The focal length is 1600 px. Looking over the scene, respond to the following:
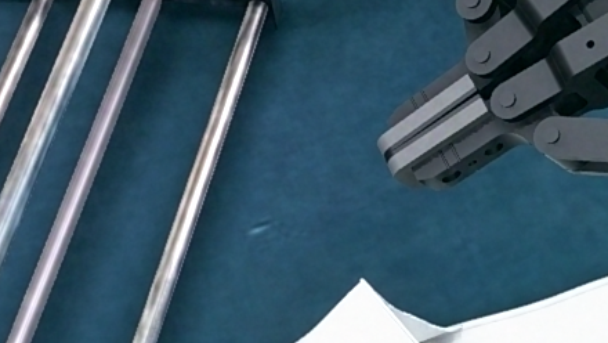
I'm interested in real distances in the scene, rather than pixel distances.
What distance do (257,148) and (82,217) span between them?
92 millimetres

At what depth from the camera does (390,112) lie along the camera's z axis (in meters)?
0.787

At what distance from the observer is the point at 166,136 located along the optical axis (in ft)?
2.611

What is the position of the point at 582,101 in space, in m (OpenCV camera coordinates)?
(0.086, -0.022, 0.504)

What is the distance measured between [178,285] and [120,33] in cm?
16.4

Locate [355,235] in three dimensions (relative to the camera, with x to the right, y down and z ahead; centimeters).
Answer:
(2.4, 3.0, 74.6)

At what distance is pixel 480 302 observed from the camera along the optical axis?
28.24 inches

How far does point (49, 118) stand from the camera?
1.874ft

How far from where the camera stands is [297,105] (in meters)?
0.797

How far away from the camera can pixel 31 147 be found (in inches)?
22.17

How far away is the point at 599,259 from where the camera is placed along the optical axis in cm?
72.3

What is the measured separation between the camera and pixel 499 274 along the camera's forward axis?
0.725 m

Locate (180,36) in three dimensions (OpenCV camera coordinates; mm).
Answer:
(-64, -70, 834)

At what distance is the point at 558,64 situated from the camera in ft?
1.594
